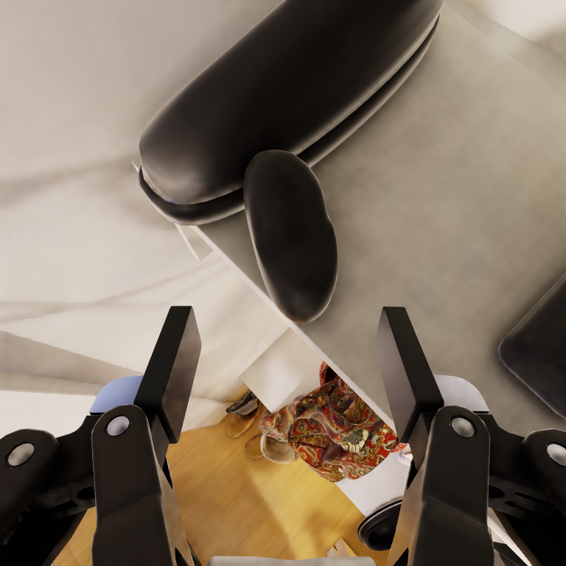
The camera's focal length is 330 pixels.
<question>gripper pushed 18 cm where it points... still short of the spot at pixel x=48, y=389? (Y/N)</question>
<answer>N.</answer>
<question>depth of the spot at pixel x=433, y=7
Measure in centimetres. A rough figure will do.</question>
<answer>22</answer>
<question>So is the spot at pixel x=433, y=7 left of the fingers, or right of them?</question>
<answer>right</answer>
